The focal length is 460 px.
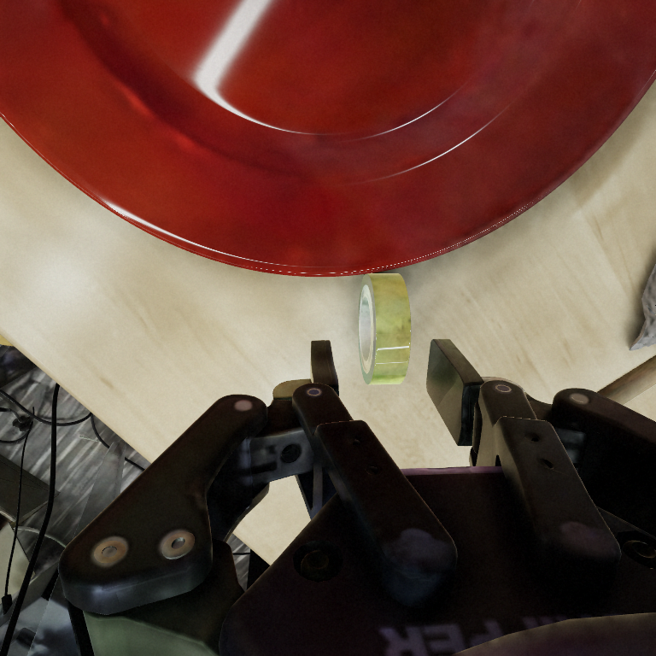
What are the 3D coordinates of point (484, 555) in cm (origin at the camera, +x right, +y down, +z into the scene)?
(2.6, 3.8, 7.6)

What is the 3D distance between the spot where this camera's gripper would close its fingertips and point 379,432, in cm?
7.6

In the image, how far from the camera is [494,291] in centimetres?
21.1

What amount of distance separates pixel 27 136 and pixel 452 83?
0.494 ft

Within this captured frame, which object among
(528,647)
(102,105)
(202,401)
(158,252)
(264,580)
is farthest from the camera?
(202,401)

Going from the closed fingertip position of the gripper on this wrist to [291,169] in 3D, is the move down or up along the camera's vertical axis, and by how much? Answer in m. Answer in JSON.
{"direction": "up", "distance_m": 0.073}

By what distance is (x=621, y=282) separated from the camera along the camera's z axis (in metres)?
0.214

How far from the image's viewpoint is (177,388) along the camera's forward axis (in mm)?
216

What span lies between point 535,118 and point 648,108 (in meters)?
0.061

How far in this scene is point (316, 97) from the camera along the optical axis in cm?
17.2

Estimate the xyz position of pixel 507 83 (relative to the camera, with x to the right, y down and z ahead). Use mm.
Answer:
(66, -90, 168)

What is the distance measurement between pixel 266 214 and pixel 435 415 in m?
0.132

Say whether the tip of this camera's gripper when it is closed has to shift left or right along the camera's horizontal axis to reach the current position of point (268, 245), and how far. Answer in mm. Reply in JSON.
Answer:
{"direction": "left", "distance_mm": 41}

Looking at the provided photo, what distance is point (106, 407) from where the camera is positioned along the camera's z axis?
0.714 feet

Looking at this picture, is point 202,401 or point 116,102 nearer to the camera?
point 116,102

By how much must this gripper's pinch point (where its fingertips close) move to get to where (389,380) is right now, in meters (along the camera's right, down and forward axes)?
(0.005, 0.007, 0.007)

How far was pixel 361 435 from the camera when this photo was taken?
0.314ft

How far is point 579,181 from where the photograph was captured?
19.5cm

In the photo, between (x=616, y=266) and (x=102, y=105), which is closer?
(x=102, y=105)

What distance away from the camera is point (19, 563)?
129.6 centimetres

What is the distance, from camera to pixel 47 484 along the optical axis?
1331 mm

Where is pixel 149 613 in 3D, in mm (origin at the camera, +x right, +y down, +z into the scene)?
(-27, 44, 70)

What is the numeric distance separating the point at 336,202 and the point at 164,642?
143mm

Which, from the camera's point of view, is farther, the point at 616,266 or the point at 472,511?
the point at 616,266

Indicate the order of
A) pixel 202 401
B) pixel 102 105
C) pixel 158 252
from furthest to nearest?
pixel 202 401 > pixel 158 252 > pixel 102 105

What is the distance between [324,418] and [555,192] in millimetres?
154

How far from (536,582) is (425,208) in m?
0.132
